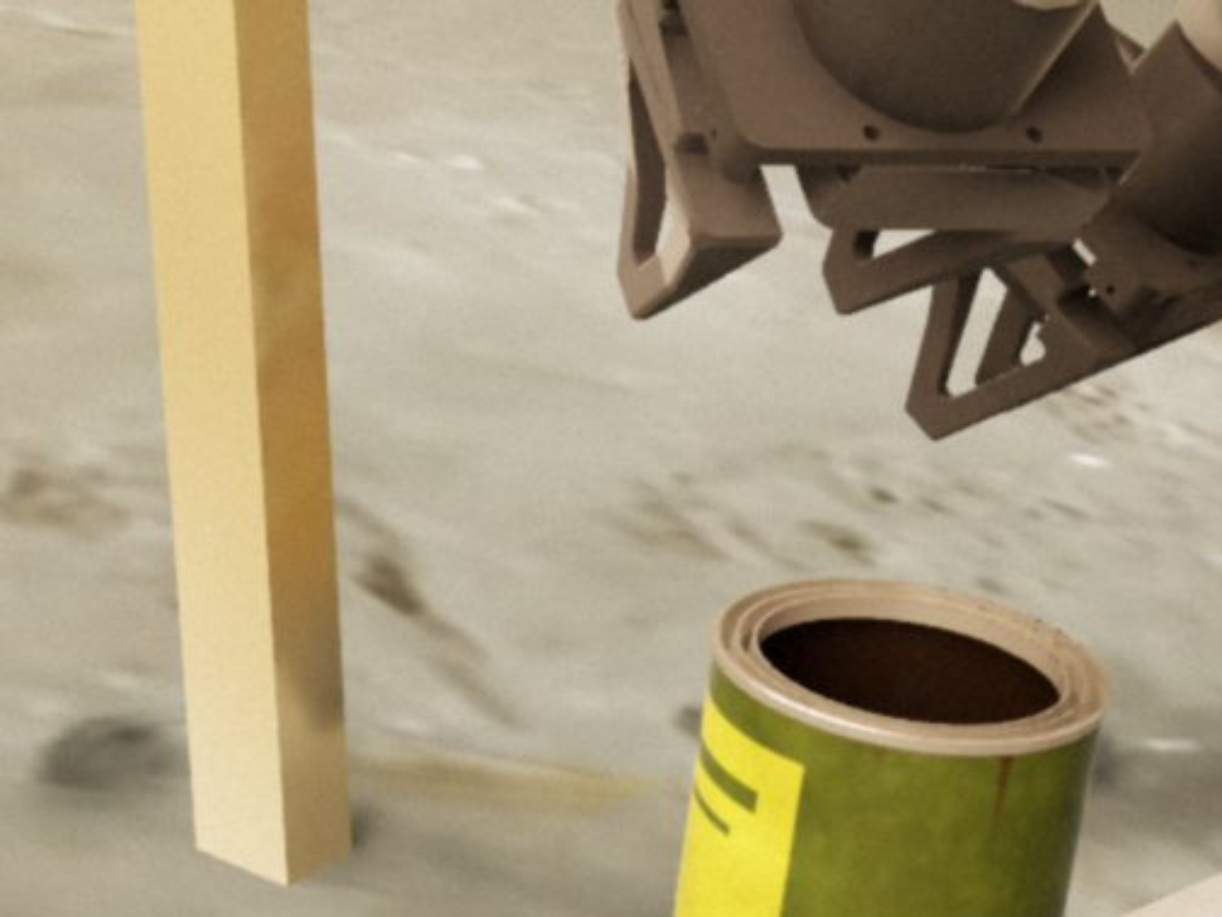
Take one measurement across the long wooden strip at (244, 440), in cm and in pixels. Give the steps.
Physical size: about 4.3 cm
Edges: (167, 445), (329, 436)
Apparent size = sqrt((329 - 167)^2 + (445 - 436)^2) = 162 px
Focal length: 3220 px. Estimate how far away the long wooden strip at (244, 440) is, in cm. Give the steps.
Distance = focal length * physical size / apparent size = 3220 * 4.3 / 162 = 85.5 cm
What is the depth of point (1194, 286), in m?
0.920
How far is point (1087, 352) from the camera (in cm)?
91.5
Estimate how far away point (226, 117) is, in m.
0.819
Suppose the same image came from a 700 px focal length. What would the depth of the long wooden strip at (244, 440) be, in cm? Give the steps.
Distance = focal length * physical size / apparent size = 700 * 4.3 / 162 = 18.6 cm
